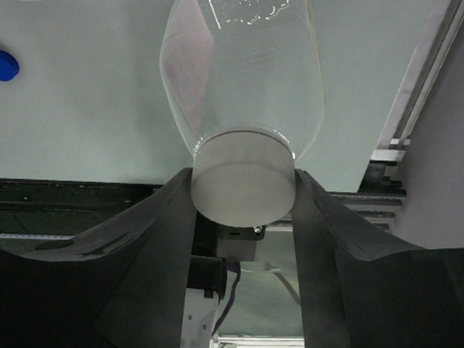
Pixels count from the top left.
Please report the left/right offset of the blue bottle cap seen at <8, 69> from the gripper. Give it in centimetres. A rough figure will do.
Left: 25 cm.
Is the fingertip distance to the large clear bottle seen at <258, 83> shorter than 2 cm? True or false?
False.
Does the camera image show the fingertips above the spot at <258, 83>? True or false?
False.
